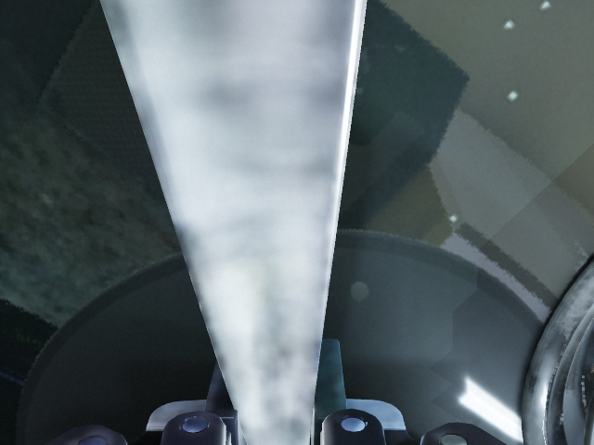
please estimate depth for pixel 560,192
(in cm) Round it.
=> Roughly 21 centimetres.
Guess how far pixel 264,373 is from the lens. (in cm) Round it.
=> I'd estimate 13 centimetres.
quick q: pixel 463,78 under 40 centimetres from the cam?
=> yes
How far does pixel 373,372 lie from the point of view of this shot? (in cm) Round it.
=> 25 centimetres, roughly.
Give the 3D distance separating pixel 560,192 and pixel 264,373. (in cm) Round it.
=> Roughly 13 centimetres.
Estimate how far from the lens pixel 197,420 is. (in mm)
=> It's roughly 128 millimetres from the lens.
